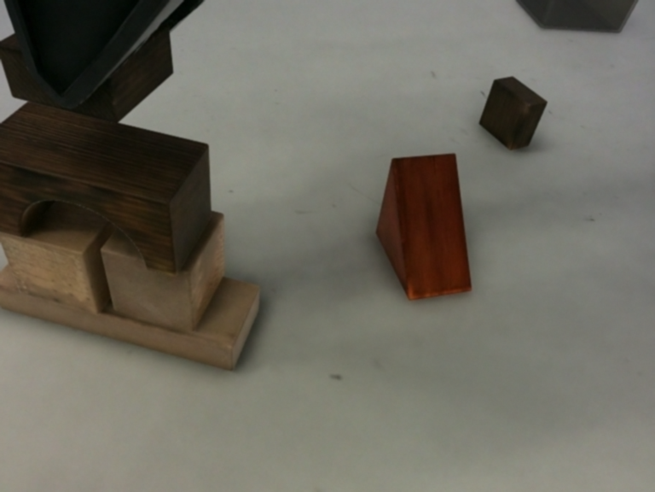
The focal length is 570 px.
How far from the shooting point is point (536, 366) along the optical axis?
22.2 centimetres

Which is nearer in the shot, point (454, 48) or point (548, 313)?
point (548, 313)

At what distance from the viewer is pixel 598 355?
9.01 inches

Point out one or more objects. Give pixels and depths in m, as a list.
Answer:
- long light wooden block (210, 339): 0.195 m
- reddish brown triangular wooden block (413, 197): 0.238 m
- light wooden cube (159, 295): 0.186 m

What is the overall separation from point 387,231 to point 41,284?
0.137m

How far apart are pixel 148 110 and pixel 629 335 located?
0.264 meters

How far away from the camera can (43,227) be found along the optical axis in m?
0.182

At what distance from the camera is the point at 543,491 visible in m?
0.186

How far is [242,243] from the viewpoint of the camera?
0.252 metres

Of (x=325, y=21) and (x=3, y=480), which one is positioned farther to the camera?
(x=325, y=21)

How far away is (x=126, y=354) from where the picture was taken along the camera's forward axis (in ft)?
0.671

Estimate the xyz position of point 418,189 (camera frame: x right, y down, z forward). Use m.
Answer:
(0.038, -0.024, 0.239)

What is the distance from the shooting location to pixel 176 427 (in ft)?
0.614

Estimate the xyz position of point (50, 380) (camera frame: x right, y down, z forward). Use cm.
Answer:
(-9.4, 4.6, 19.4)

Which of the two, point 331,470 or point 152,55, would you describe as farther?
point 331,470

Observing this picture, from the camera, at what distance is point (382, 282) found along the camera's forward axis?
244mm

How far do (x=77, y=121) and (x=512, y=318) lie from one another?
179mm

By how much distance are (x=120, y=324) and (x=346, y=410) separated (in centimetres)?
8.4
